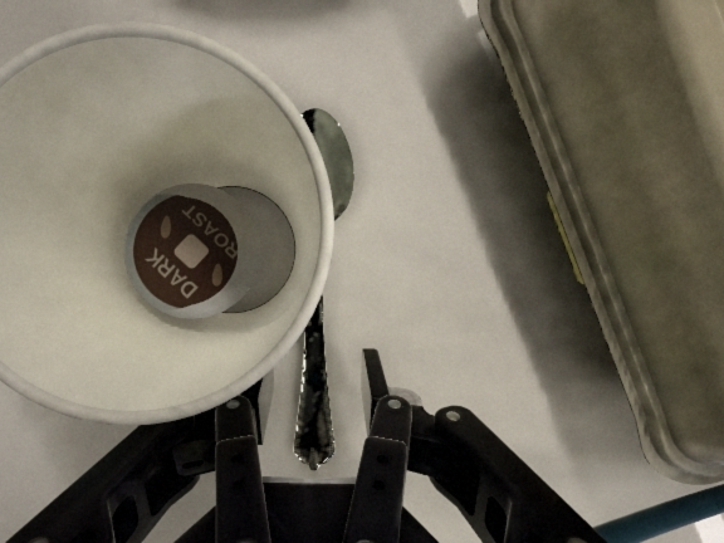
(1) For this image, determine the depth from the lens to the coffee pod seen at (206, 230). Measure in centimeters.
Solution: 14.8
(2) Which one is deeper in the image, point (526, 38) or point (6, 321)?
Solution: point (526, 38)
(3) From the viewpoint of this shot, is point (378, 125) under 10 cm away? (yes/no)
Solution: No.
